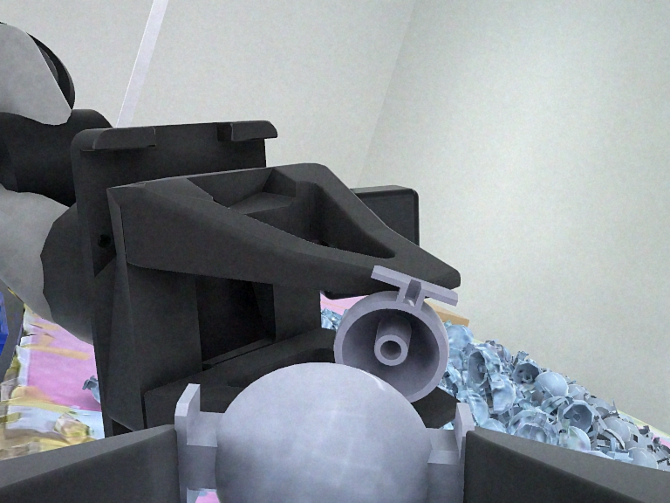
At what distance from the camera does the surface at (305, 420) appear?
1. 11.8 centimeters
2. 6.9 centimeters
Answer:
2
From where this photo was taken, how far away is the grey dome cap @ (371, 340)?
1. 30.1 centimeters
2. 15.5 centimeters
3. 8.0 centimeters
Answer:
2
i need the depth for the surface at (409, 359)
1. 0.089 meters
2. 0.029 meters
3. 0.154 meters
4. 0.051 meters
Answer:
3
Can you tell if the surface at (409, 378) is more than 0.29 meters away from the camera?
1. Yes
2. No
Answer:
2
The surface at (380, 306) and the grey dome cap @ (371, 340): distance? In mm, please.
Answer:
18 millimeters
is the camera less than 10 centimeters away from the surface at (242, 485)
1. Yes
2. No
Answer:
1
